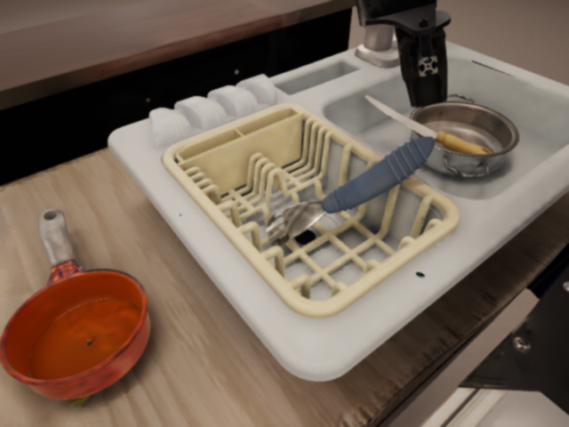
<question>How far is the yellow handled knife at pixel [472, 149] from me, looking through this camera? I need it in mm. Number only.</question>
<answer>382</answer>
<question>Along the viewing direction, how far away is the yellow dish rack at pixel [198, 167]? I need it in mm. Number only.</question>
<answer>299</answer>
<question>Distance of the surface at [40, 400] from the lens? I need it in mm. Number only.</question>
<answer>266</answer>
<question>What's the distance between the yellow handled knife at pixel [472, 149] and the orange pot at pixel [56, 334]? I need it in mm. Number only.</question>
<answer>379</answer>
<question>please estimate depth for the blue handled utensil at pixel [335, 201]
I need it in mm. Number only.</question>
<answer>292</answer>
